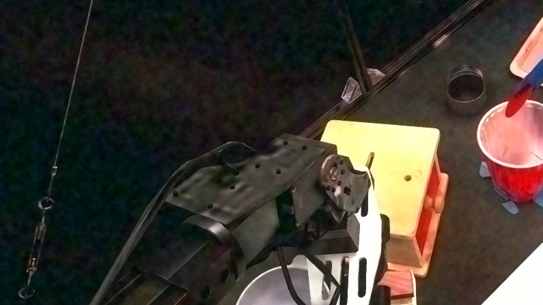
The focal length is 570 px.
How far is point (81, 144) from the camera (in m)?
0.66
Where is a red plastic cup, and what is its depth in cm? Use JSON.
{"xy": [522, 155], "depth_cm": 75.1}
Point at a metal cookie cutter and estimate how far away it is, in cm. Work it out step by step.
Pixel: (476, 81)
Endpoints: (447, 92), (485, 89)
Span in pixels = √((485 − 447)² + (92 − 89)²) = 38 px
Actual span ≈ 5.6 cm
Depth = focal length × actual span ÷ span in pixels = 570 × 5.6 ÷ 38 = 84.0 cm
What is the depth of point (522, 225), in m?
0.70
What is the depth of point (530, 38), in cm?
88.2
